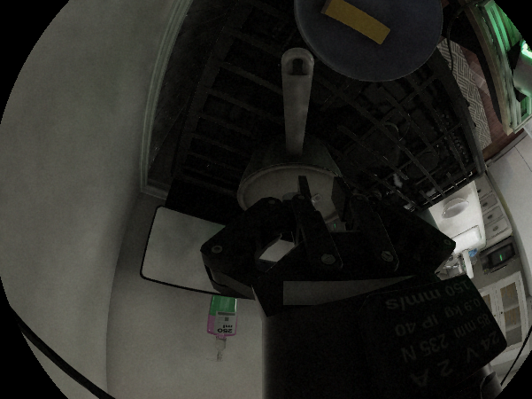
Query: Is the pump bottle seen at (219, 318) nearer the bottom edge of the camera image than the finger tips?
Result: Yes
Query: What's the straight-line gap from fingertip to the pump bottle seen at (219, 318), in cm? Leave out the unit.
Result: 39.9
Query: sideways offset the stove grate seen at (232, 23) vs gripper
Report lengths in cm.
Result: 9.7 left
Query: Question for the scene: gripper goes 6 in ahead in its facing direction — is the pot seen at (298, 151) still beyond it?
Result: No
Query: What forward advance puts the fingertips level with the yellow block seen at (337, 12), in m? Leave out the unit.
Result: 0.079
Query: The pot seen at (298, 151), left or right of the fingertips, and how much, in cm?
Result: 1.0 left
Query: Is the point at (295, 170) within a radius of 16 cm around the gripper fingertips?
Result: Yes
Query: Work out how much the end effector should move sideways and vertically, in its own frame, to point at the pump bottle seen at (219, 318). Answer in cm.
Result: 17.6 left; 35.4 down
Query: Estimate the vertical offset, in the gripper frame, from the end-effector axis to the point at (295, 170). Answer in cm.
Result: 2.9 down
